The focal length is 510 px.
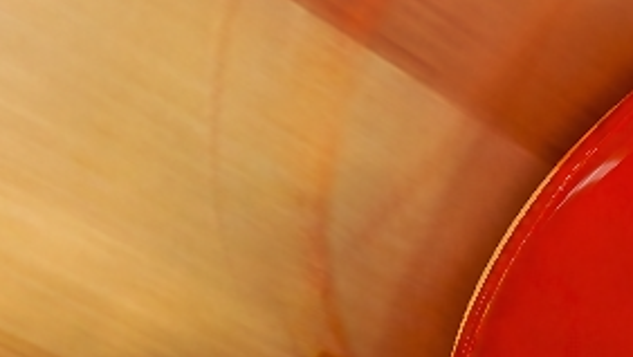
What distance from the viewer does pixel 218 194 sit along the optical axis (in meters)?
0.11

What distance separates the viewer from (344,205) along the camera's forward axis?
0.11 m

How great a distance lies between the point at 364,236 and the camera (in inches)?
4.58

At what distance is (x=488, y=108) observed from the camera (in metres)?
0.12

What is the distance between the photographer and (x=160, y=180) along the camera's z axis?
0.334ft

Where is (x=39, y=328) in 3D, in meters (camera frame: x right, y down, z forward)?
(-0.062, 0.034, 0.100)

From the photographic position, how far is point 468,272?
0.408 ft

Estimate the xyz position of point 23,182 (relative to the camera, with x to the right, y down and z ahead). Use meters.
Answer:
(-0.061, 0.001, 0.094)

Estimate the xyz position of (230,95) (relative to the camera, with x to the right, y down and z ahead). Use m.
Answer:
(-0.018, -0.017, 0.103)

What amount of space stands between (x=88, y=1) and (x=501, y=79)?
8.3 centimetres

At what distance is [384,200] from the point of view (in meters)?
0.12

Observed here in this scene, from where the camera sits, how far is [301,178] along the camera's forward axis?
4.33 inches

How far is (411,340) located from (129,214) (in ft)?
0.23

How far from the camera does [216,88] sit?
0.333 feet

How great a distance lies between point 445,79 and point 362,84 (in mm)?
17
